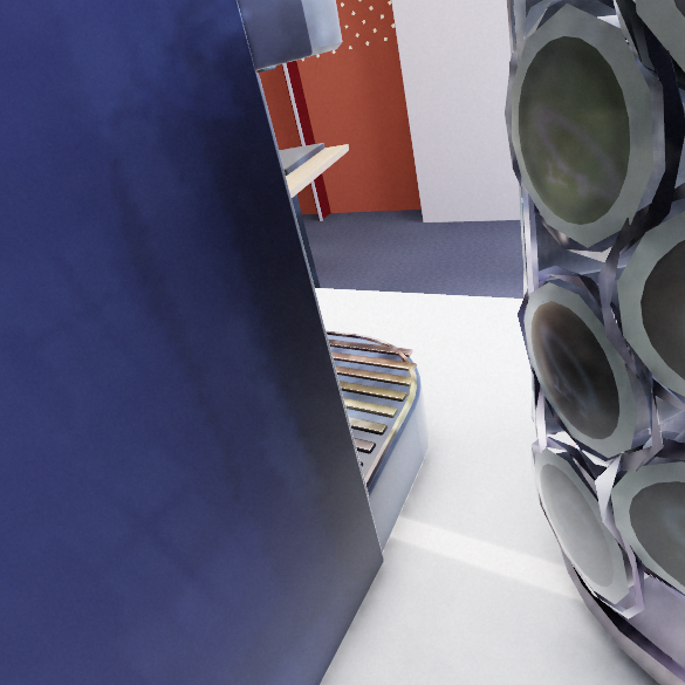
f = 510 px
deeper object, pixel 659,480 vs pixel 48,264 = pixel 659,480
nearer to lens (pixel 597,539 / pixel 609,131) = pixel 609,131
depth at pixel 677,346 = 10.7 cm
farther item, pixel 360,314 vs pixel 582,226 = pixel 360,314
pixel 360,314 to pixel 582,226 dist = 33.0 cm
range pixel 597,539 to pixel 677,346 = 8.0 cm
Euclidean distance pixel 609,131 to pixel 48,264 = 10.9 cm
